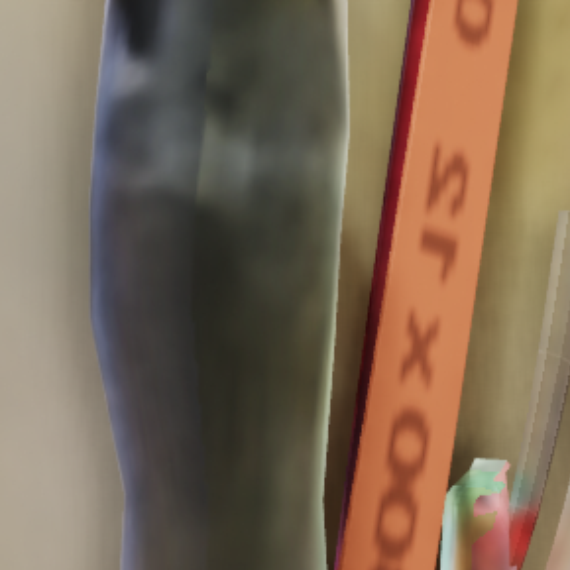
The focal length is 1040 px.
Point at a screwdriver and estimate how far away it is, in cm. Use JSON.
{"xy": [170, 197], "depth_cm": 12.0}
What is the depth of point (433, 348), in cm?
15.2
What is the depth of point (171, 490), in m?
0.124
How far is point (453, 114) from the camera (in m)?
0.157
